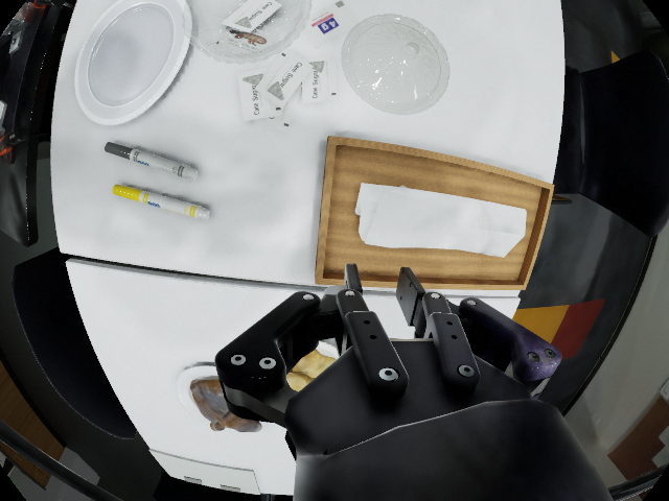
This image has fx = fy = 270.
The wooden tray wall at column 451, row 159 vs the clear lid at column 400, row 68, which is nearer the lens? Reply in plain English.
The nearer to the camera, of the wooden tray wall at column 451, row 159 and the clear lid at column 400, row 68, is the clear lid.
Could you estimate how far the white paper napkin at column 399, row 216 is from the camera? Reply in plain English.
The distance between the lens and the white paper napkin at column 399, row 216 is 29.0 cm.
Determine the distance from the clear lid at column 400, row 68 to the clear bowl at column 205, row 18. Reply in plain English.
In the real scene, the clear lid at column 400, row 68 and the clear bowl at column 205, row 18 are separated by 21.1 cm, point to point.
Please tell me the depth of the sugar packet at column 286, row 72 as seen from the camera. Reply in plain English.
The sugar packet at column 286, row 72 has a depth from the camera of 23.8 cm.
which of the clear bowl at column 205, row 18 and the spot at column 134, row 167 does the camera see from farther away
Reply in plain English.
Between the spot at column 134, row 167 and the clear bowl at column 205, row 18, the one that lies farther from the camera is the spot at column 134, row 167.
Give me the depth of the spot at column 358, row 390. Reply in plain English.
Measured from the camera, the spot at column 358, row 390 is 7.3 cm away.
